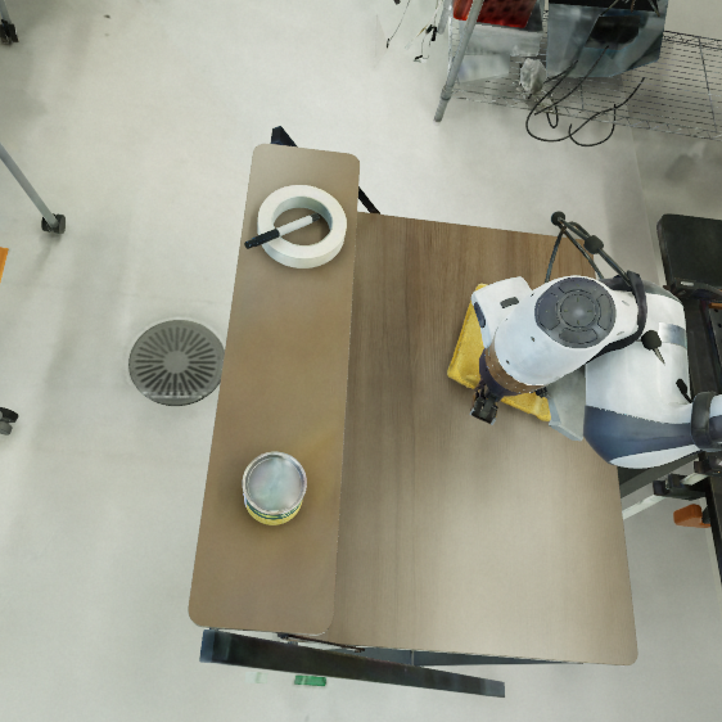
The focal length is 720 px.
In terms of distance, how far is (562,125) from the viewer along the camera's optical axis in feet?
7.423

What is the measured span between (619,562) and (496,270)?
452mm

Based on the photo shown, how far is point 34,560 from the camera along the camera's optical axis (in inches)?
59.22

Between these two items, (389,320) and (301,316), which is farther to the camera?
(389,320)

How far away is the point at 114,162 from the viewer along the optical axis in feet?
6.428

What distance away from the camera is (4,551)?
1.503 m

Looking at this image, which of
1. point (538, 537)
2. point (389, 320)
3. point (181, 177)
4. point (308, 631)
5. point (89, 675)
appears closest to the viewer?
point (308, 631)

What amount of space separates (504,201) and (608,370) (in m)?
1.478

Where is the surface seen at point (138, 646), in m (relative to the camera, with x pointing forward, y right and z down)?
(1.466, -0.451, 0.579)

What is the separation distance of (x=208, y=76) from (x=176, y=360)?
36.92 inches

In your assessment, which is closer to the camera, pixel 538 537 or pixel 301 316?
pixel 301 316

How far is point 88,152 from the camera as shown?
77.20 inches

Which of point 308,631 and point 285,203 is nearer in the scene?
point 308,631

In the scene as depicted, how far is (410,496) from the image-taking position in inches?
37.44

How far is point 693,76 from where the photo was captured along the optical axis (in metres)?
2.447

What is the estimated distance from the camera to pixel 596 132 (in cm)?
227.0

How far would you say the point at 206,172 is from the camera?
1989mm

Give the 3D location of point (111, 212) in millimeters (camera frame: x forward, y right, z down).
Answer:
(1890, -659, -391)

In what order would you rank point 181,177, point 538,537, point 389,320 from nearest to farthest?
point 538,537
point 389,320
point 181,177

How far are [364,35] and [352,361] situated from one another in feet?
5.443

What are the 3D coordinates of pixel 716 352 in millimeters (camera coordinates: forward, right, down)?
(1028, 497, -12)

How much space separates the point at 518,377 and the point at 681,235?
51.8 cm

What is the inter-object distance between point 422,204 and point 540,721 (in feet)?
4.314
